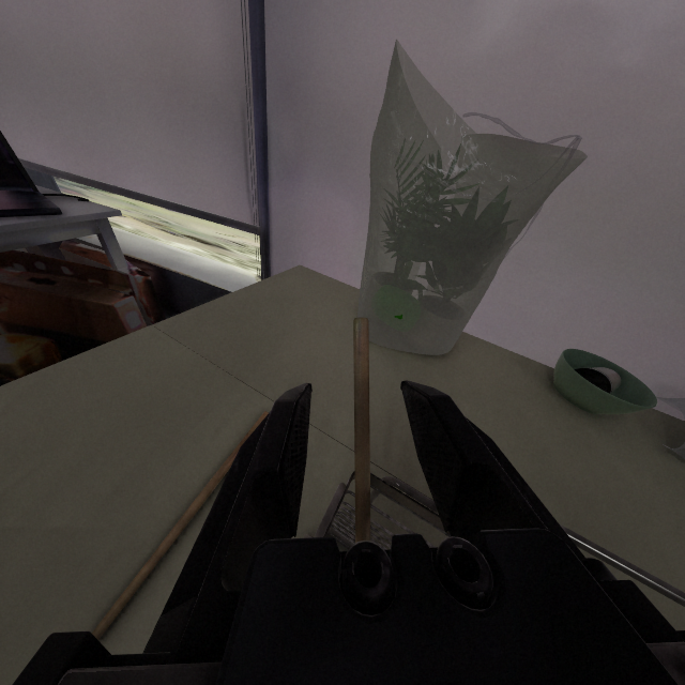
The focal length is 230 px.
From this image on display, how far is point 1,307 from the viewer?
0.924 metres

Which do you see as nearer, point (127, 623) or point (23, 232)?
point (127, 623)

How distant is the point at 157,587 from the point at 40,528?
110 mm

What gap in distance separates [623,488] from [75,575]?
586 millimetres

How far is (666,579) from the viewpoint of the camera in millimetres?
233

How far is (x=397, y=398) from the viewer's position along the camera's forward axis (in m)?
0.351

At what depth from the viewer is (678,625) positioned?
20.8 cm

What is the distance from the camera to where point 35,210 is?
69.5 cm

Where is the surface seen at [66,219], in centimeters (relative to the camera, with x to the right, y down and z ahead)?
(-89.2, -39.7, 73.9)

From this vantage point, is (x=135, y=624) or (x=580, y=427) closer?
(x=135, y=624)

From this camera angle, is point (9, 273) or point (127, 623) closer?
point (127, 623)

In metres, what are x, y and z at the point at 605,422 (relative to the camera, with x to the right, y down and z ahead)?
(0.453, 0.137, 0.394)

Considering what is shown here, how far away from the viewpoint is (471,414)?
35.3 cm

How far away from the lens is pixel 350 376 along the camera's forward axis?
1.209 ft

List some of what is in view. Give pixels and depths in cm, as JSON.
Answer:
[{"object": "silver wire basket", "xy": [379, 488], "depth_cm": 12.0}, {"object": "wooden chopstick", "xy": [361, 349], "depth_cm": 10.8}, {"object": "green bowl", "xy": [609, 404], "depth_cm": 36.3}, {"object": "bagged potted plant", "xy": [415, 227], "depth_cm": 27.4}]

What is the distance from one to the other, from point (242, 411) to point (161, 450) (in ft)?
0.277

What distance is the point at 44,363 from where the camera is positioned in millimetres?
888

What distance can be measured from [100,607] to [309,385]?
0.234 metres
